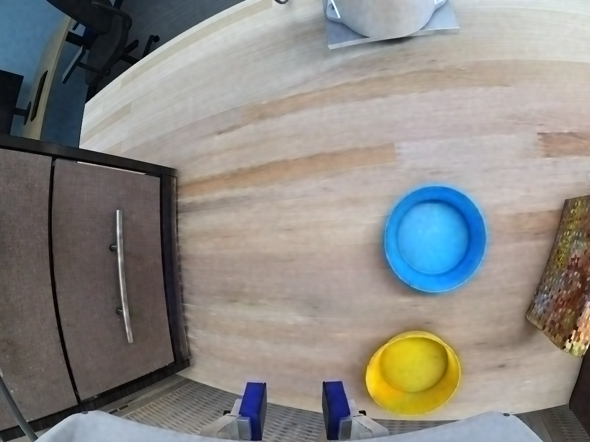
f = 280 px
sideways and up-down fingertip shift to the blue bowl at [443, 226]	right 0.18 m; up 0.11 m
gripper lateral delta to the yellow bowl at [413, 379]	right 0.16 m
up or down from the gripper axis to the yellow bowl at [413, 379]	down
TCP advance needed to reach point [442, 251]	0.16 m
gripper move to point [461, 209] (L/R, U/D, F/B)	right 0.20 m; up 0.13 m; forward 0.14 m
